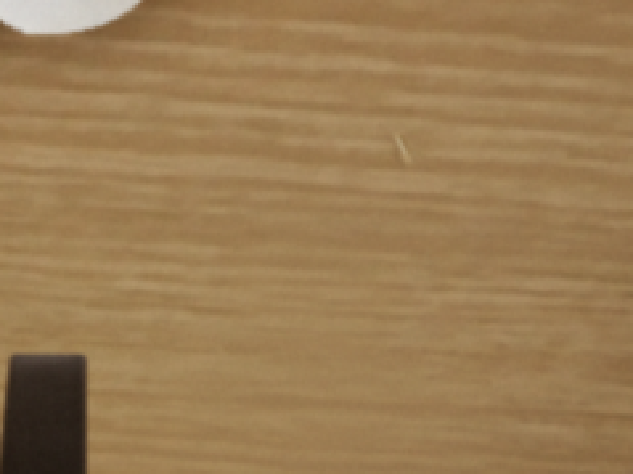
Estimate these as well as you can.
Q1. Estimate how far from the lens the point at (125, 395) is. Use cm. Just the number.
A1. 36.5

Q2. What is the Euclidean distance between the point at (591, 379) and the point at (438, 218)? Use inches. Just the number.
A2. 1.8

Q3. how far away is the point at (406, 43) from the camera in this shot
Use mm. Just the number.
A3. 351

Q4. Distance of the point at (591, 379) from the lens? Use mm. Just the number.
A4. 373

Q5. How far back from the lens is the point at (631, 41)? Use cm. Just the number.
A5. 35.5

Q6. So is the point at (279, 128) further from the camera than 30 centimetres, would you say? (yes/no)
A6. Yes

